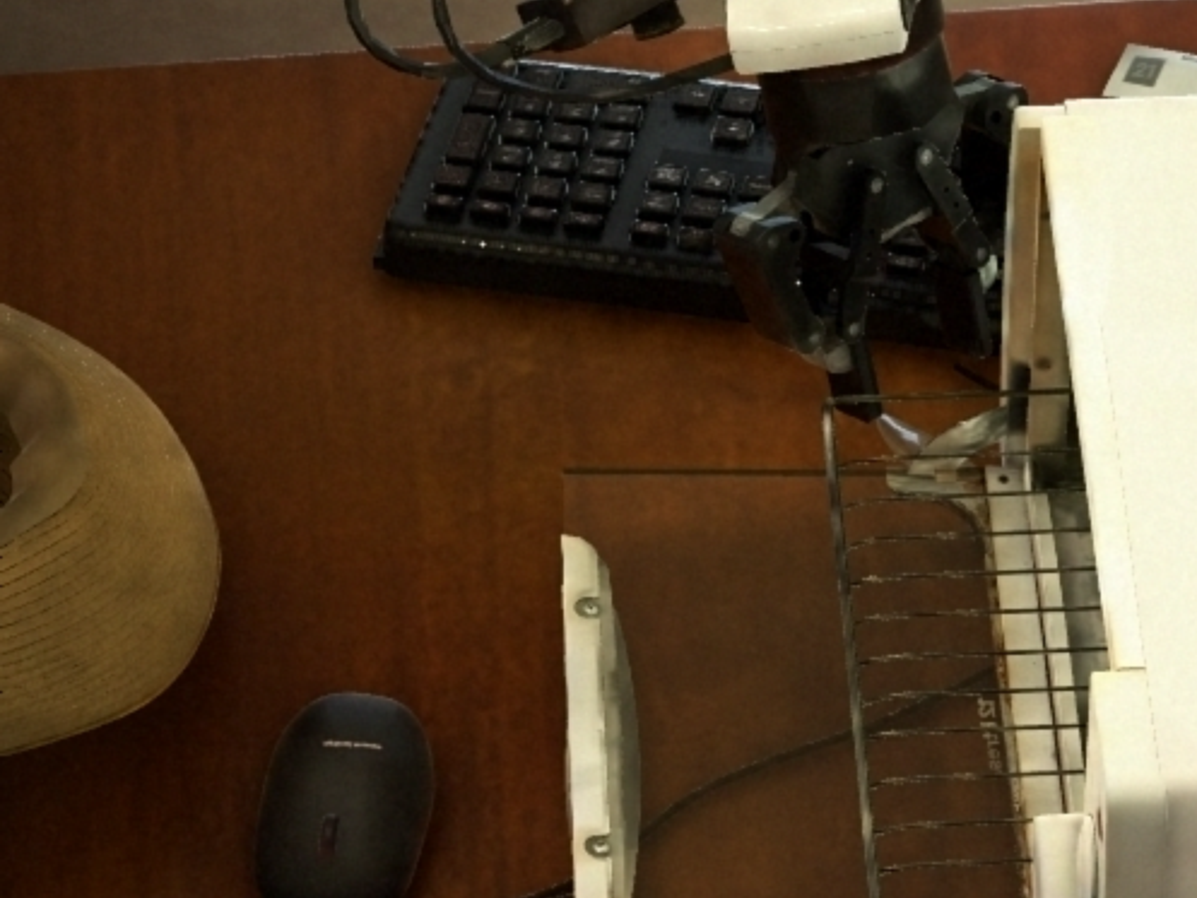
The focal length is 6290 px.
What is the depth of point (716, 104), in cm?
257.0
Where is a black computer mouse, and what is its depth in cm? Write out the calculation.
Pixel: (362, 745)
Edge pixels: (262, 791), (425, 832)
Span in pixels = √((425 - 262)² + (832 - 791)²) = 168 px
Physical span ≈ 6.0 cm
Depth = focal length × physical span / span in pixels = 6290 × 6.0 / 168 = 224.6 cm
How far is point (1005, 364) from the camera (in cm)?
236.6
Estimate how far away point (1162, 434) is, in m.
2.15
